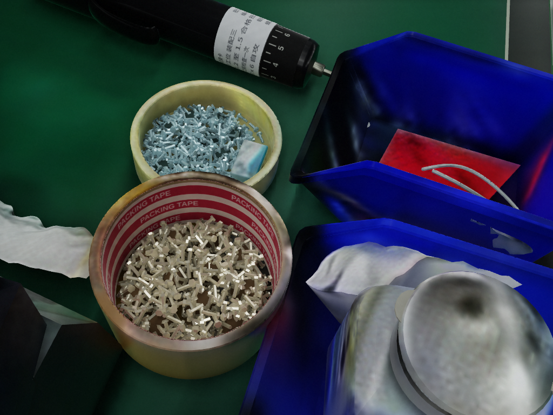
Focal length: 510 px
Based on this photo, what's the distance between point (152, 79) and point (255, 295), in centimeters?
about 16.6cm
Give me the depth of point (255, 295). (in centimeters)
about 23.8cm
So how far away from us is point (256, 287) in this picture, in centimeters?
about 24.0cm
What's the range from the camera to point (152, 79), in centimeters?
about 32.5cm
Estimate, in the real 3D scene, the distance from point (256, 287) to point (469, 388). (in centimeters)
about 12.2cm
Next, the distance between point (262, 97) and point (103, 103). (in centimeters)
about 9.8cm
